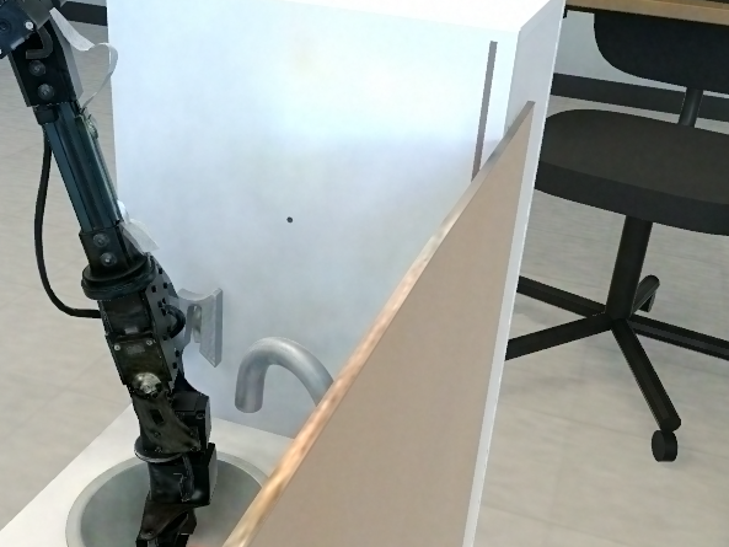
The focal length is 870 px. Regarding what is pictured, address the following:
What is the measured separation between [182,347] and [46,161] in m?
0.171

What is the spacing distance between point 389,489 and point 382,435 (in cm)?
5.5

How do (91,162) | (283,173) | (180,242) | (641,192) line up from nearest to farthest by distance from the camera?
(91,162) → (283,173) → (180,242) → (641,192)

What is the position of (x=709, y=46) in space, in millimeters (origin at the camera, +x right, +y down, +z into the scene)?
(698, -460, 1744)

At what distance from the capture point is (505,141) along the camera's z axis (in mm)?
587

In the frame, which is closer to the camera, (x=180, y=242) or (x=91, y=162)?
(x=91, y=162)

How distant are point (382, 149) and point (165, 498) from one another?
301 mm

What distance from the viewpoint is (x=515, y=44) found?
566 mm

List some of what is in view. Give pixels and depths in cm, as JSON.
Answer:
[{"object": "spout", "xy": [300, 355], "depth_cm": 58.2}]

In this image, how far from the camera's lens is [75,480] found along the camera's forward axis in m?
0.697

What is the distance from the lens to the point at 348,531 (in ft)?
1.181

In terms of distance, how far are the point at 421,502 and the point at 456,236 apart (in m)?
0.182

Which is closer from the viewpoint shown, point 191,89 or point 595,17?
point 191,89

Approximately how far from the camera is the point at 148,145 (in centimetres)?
69.0

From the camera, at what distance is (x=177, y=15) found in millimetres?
636

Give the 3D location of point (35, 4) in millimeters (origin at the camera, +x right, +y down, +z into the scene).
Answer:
(-175, -143, 463)

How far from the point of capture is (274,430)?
76.8cm

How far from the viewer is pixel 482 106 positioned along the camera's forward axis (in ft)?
1.935
